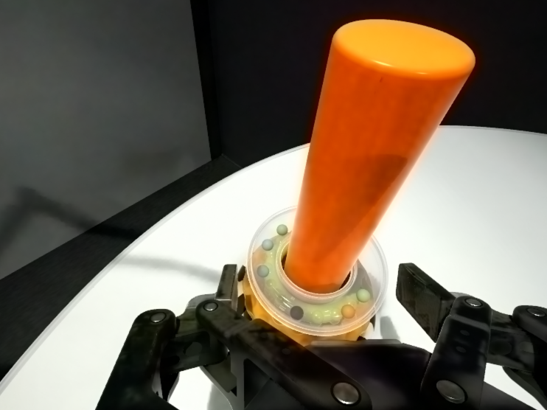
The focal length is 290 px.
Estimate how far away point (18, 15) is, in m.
0.97
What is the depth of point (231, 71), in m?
1.55
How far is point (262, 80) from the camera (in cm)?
141.8
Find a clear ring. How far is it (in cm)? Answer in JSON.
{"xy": [347, 314], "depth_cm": 14.5}
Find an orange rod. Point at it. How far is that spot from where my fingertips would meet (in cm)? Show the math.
Where the fingertips would meet: pixel (315, 271), depth ≈ 17.0 cm
Orange rod: pixel (374, 71), depth ≈ 7.4 cm
Ahead = object depth - fingertip depth = 7.4 - 17.0 = -9.6 cm
Right of the fingertips ≈ -0.2 cm
Down from the fingertips ≈ -7.1 cm
Distance = √(ahead² + right² + down²) = √((-9.6)² + (-0.2)² + (-7.1)²) = 11.9 cm
